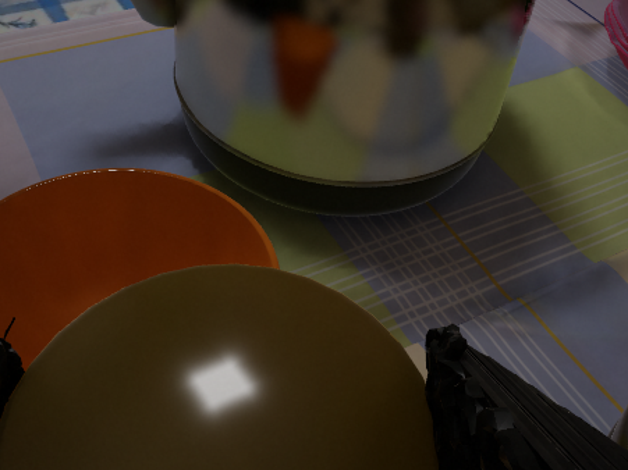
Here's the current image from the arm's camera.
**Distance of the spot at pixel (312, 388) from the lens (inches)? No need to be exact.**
3 inches

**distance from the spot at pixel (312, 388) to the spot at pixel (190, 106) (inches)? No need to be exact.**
16 inches

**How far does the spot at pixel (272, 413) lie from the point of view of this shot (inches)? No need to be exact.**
3 inches

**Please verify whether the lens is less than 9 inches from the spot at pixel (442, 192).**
no

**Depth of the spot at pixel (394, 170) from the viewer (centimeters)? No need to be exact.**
44 centimeters

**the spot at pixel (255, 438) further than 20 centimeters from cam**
no

